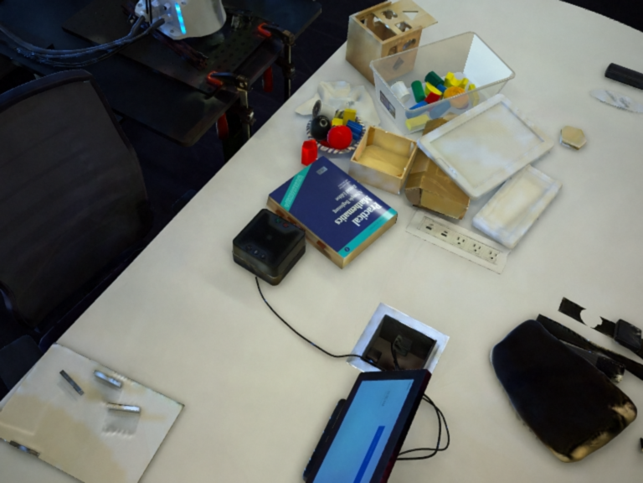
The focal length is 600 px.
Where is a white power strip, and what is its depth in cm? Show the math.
Location: (456, 245)
Opposite edges: (411, 218), (506, 262)
Span in pixels = sqrt((506 - 411)^2 + (262 - 218)^2) = 105 px
Physical span: about 23.6 cm
Distance = focal length * physical span / span in pixels = 600 * 23.6 / 105 = 134.9 cm
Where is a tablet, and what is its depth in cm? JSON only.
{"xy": [376, 397], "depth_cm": 105.5}
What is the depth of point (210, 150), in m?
2.515
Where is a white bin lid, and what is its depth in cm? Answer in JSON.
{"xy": [465, 141], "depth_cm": 149.9}
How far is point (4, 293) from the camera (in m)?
1.302
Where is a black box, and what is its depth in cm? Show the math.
Location: (254, 249)
Opposite edges: (242, 229), (296, 263)
Span in pixels = sqrt((296 - 242)^2 + (263 - 229)^2) = 64 px
Physical span: about 13.8 cm
Distance = focal length * physical span / span in pixels = 600 * 13.8 / 64 = 129.4 cm
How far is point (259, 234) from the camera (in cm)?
129.0
